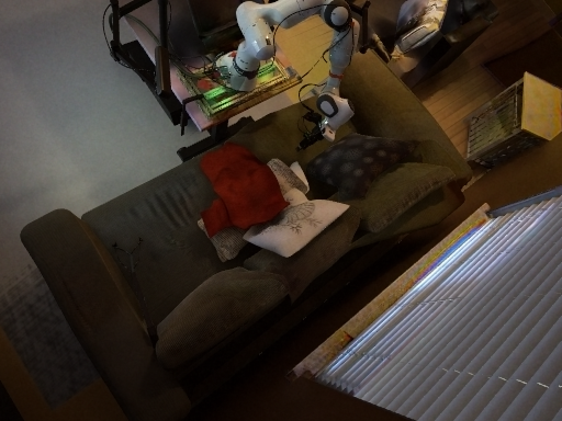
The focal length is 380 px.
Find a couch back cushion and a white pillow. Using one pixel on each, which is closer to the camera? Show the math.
Couch back cushion: at (183, 338), depth ≈ 138.4 cm
White pillow: at (290, 237), depth ≈ 163.8 cm
Comparison: 138.4 < 163.8
Closer: couch back cushion
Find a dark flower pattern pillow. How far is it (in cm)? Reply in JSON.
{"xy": [358, 157], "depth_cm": 203.7}
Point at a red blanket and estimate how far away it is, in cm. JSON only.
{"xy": [237, 175], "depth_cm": 201.9}
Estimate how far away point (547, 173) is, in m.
1.85
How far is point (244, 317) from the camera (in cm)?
147.8
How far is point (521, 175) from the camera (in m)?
2.16
